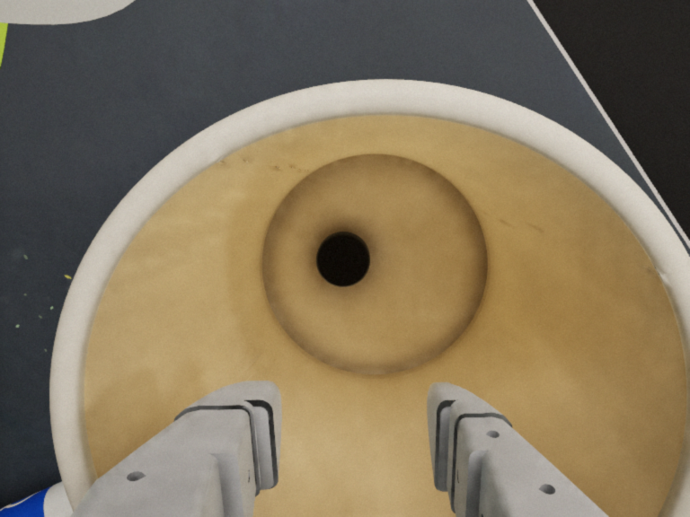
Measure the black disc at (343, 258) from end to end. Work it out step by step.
Actual size ≈ 1.3 cm
Opposite edges: (343, 231), (343, 286)
Size in pixels = 286 − 231 = 55 px
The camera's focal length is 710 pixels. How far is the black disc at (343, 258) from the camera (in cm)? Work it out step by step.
Distance = focal length × actual size / size in pixels = 710 × 1.3 / 55 = 16.8 cm
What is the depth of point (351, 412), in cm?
16.4
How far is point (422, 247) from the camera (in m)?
0.18
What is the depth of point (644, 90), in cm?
17.7
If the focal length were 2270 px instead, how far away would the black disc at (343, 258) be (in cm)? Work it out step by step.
Distance = focal length × actual size / size in pixels = 2270 × 1.3 / 55 = 53.7 cm
